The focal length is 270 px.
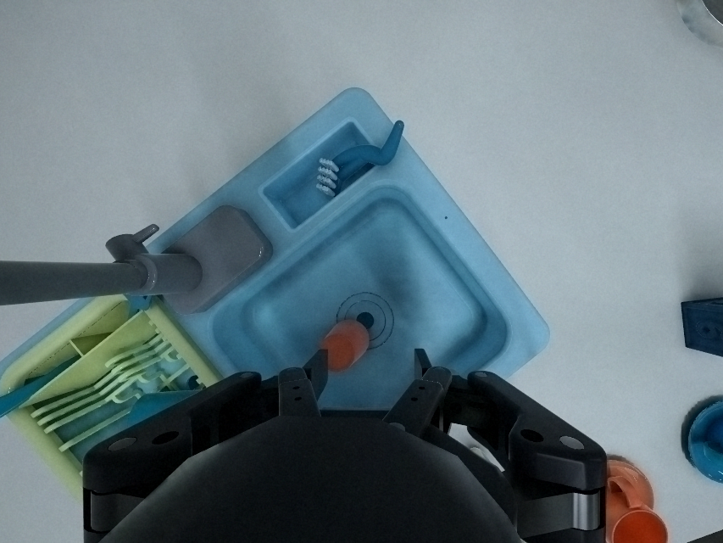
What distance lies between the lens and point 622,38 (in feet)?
0.89

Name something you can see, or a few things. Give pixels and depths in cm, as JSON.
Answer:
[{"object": "blue brush", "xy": [352, 165], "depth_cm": 21.3}, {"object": "grey toy faucet", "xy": [216, 253], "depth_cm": 20.9}, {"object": "orange cylinder", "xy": [345, 354], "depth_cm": 22.2}, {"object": "dark blue block", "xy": [703, 321], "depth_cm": 24.9}, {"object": "green dish rack", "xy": [87, 333], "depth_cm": 24.5}]

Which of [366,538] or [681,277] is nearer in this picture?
[366,538]

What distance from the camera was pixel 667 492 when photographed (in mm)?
275

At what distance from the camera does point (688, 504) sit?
0.27 metres

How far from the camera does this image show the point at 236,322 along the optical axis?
26.5cm

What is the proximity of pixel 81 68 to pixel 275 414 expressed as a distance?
1.503 feet

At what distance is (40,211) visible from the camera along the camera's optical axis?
0.35m

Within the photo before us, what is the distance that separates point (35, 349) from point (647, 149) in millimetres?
614

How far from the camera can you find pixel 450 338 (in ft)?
0.86

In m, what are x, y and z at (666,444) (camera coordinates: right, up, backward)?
(0.367, -0.206, -0.274)

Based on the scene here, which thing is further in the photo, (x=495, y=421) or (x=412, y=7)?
(x=412, y=7)

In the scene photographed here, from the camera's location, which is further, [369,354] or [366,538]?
[369,354]

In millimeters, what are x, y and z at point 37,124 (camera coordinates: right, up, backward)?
(-360, 167, -350)

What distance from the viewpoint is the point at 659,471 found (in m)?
0.28

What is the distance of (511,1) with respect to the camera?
0.938 feet

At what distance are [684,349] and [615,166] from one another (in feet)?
0.76

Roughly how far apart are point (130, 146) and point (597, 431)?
0.64m
